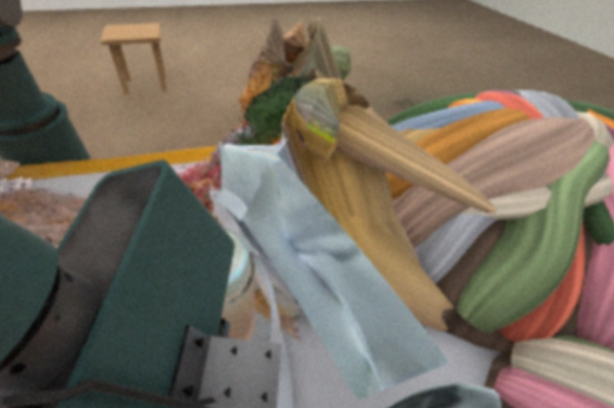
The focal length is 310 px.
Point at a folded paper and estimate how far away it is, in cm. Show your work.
Location: (348, 291)
Edge pixels: (228, 147), (404, 381)
Apparent span = √((404 − 228)² + (381 − 147)²) = 293 px
Real span ≈ 22.3 cm
Distance from the camera = focal length × real span / apparent span = 310 × 22.3 / 293 = 23.6 cm
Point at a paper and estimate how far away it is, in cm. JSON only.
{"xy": [236, 196], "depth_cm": 29.6}
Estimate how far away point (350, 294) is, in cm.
21.6
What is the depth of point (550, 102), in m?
0.433
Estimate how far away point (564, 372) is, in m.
0.313
